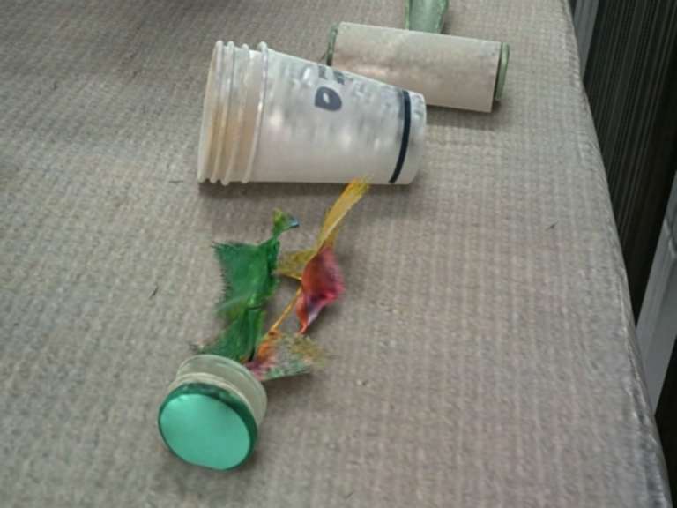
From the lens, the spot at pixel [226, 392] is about 443 millimetres away.
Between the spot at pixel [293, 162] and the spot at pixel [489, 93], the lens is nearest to the spot at pixel [293, 162].
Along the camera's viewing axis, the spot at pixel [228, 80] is 594 millimetres out.
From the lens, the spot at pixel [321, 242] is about 569 millimetres away.
